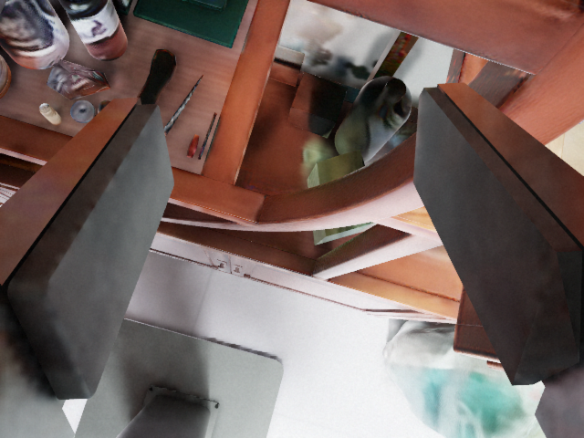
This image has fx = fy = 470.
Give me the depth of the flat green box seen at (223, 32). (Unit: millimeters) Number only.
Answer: 493
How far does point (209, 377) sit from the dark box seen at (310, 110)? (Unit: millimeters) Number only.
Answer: 838
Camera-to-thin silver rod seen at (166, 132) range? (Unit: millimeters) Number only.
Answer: 469
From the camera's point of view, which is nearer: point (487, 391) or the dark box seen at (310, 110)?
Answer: dark box seen at (310, 110)
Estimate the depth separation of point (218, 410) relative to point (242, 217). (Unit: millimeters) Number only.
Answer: 801
